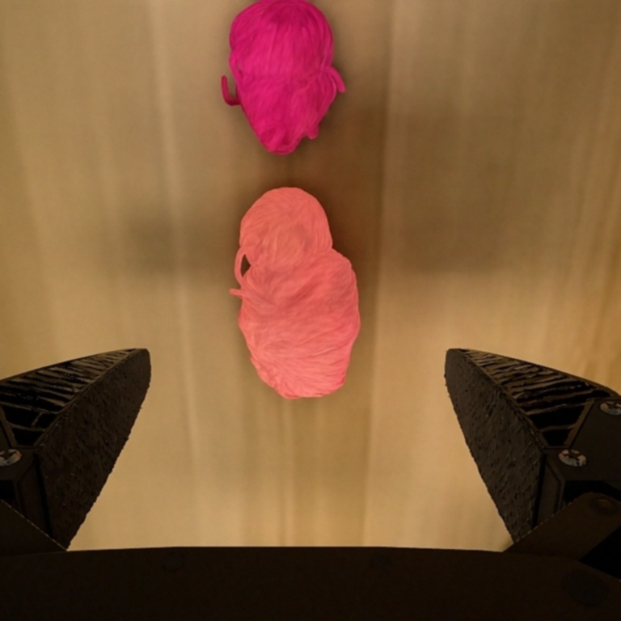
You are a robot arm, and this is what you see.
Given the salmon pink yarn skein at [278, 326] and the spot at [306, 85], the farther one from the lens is the salmon pink yarn skein at [278, 326].
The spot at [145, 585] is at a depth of 6.7 centimeters.
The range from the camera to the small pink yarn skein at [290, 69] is 20.4 centimeters.
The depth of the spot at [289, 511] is 33.2 centimeters.
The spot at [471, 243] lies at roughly 26.6 centimeters from the camera.
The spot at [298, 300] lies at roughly 23.4 centimeters from the camera.
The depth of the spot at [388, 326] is 28.4 centimeters.
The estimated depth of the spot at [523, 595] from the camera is 6.6 centimeters.
